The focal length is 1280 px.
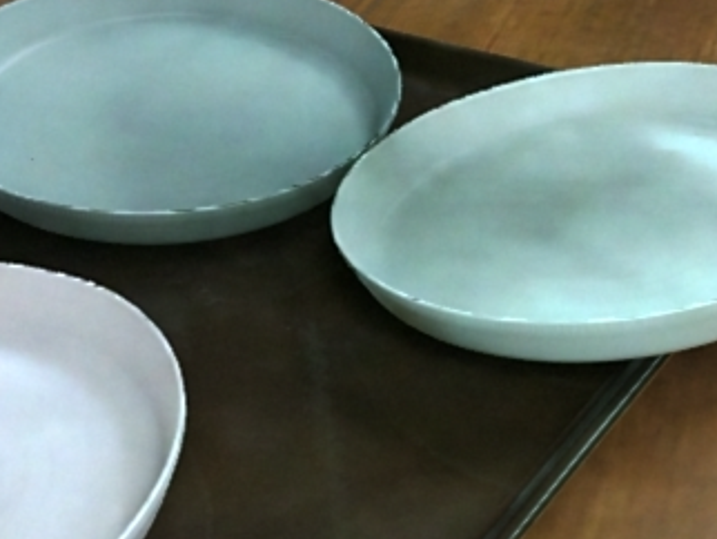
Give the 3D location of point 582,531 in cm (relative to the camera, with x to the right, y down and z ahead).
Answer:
(6.1, 7.1, 34.2)

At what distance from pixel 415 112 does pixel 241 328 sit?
15.7 cm

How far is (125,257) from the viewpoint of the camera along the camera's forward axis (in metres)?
0.472

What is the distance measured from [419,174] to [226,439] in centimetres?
15.3

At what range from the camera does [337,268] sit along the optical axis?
17.87 inches

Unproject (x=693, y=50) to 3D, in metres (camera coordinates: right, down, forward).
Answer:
(0.151, -0.099, 0.579)

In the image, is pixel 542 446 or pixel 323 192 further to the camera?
pixel 323 192

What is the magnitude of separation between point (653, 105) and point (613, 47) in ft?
0.301

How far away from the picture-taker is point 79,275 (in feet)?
1.527

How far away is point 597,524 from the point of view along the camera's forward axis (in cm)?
34.4

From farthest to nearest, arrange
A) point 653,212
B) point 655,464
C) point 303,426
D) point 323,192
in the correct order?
point 323,192, point 653,212, point 303,426, point 655,464

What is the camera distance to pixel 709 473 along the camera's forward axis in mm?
356

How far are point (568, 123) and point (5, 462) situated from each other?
255mm

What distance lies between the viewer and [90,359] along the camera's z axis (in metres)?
0.417

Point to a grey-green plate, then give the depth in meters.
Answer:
[132, 145], 0.518 meters

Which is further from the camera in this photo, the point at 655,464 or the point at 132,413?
the point at 132,413

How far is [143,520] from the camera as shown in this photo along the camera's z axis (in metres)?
0.329

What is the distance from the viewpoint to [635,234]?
1.413 feet
